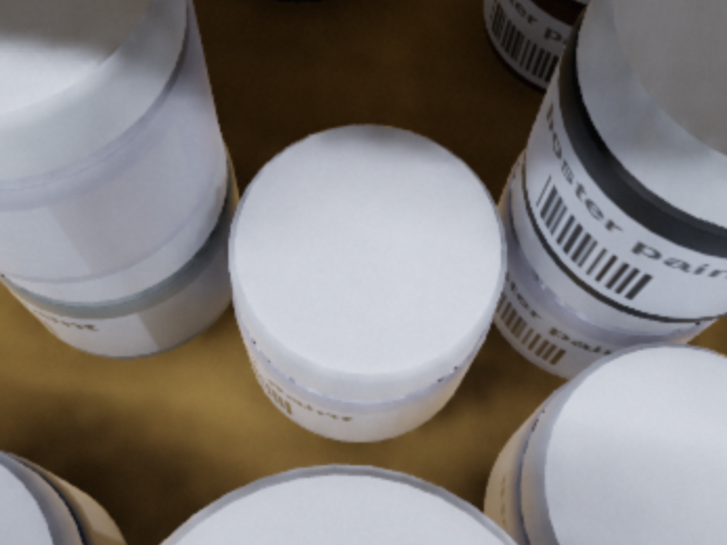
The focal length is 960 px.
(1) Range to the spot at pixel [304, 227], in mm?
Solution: 158 mm
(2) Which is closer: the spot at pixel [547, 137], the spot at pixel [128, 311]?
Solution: The spot at pixel [547, 137]
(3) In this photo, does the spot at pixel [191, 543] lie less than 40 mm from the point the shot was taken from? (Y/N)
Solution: N
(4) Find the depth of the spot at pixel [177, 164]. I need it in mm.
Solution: 138 mm
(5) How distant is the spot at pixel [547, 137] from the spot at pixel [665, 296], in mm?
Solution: 29 mm
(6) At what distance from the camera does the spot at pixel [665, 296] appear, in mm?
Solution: 142 mm
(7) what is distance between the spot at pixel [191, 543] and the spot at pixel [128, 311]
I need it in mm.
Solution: 87 mm
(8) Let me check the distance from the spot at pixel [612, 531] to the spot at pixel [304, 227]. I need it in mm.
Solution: 67 mm
